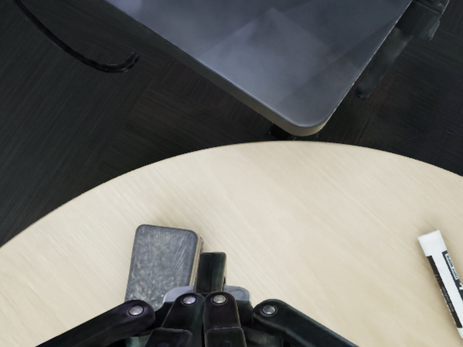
In the photo, the surface at (x=327, y=62) is found to the right of the gripper.
The along-axis distance from the fingertips to the surface at (x=400, y=313) works out to 10.7 cm.
The left-right offset of the surface at (x=400, y=313) with respect to the end effector is 14.9 cm to the right.
Compared with the jaws, the surface at (x=274, y=120) is off to the right.
To be level with the surface at (x=327, y=62), the gripper must still advance 13.7 cm.
